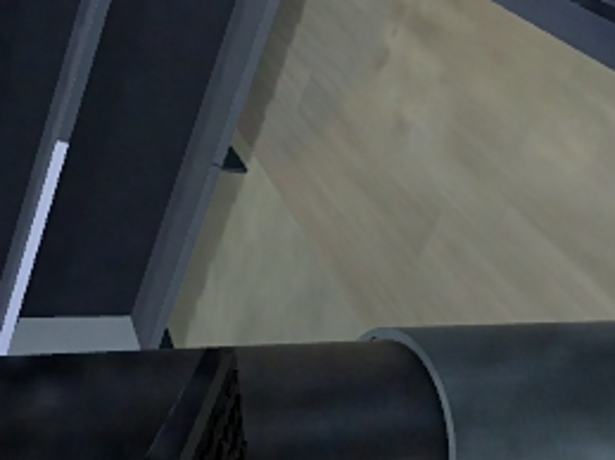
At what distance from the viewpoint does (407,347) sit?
1.939 feet

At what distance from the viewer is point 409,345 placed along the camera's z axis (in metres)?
0.585

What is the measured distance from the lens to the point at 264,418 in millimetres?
481

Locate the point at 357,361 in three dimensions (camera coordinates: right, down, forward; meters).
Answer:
(0.041, 0.095, 0.549)

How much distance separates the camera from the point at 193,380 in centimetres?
13.7

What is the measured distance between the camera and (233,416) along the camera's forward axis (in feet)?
0.466

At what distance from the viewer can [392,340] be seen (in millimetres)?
609

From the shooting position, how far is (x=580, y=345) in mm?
661

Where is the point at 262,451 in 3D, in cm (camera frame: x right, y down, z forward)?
(-2.3, 13.2, 47.1)

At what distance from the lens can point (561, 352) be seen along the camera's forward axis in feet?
2.095

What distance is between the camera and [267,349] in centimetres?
53.9
